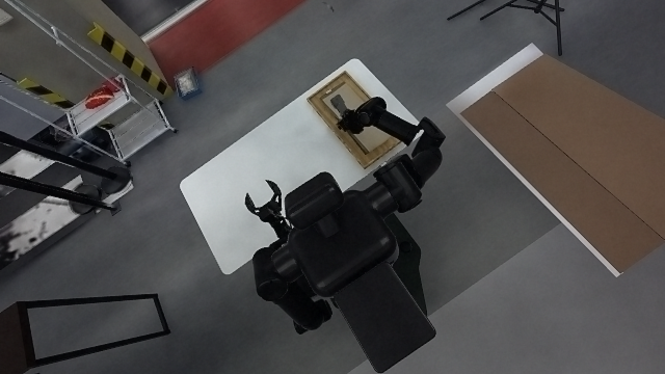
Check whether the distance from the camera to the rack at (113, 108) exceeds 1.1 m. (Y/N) Y
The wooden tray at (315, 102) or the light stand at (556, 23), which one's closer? the wooden tray
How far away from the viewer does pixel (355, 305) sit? 0.64 m
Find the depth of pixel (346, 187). 1.41 m
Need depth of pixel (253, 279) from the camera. 2.18 m
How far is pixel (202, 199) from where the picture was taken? 1.54 m
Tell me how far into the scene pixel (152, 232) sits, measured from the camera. 2.46 m
